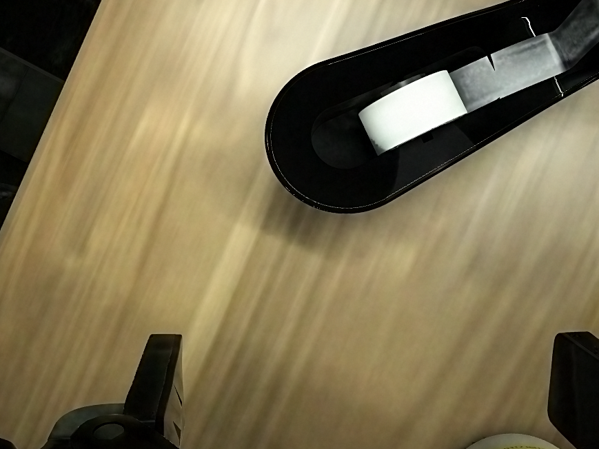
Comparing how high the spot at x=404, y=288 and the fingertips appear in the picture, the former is higher.
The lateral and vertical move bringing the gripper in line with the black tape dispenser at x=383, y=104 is 1.3 inches right and 1.8 inches up.
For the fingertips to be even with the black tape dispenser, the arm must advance 4.9 inches.
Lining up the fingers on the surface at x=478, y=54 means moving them 3.0 inches right and 2.6 inches up.
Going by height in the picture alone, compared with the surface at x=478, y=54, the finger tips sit lower.
